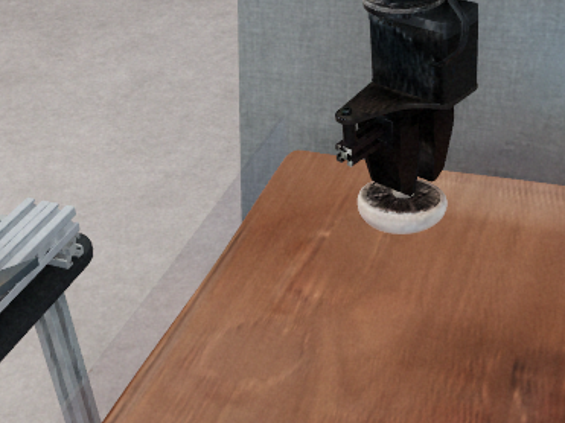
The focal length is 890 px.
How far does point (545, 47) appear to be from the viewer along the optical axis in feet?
2.099

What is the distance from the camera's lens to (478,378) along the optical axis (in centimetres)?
48.7

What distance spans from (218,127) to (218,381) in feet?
5.377

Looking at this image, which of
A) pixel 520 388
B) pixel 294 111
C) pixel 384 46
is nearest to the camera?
pixel 384 46

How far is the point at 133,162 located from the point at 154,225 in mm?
263

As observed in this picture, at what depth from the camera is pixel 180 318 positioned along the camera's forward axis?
54.4 centimetres

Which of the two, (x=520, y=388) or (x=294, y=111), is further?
(x=294, y=111)

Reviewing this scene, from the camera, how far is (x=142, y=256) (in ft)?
5.660

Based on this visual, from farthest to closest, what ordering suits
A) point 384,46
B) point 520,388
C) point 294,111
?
1. point 294,111
2. point 520,388
3. point 384,46

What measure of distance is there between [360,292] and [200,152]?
1.499 m

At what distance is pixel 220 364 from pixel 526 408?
168 mm

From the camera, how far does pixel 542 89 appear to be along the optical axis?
0.652 metres

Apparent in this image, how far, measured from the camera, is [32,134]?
7.061ft

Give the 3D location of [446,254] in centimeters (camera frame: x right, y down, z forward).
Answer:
(10.5, 2.8, 57.3)

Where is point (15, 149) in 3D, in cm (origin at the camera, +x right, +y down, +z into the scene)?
(-63.4, -14.7, 209.9)

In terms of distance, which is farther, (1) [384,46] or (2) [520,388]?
(2) [520,388]

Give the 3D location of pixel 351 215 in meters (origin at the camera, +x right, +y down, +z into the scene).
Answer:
(0.047, 0.003, 0.616)

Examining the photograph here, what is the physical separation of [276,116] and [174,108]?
149.2 centimetres

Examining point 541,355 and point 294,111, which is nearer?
point 541,355

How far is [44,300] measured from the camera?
0.587m

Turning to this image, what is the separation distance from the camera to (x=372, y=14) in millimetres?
424

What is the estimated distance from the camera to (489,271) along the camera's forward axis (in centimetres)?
55.7

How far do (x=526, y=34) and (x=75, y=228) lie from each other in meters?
0.350
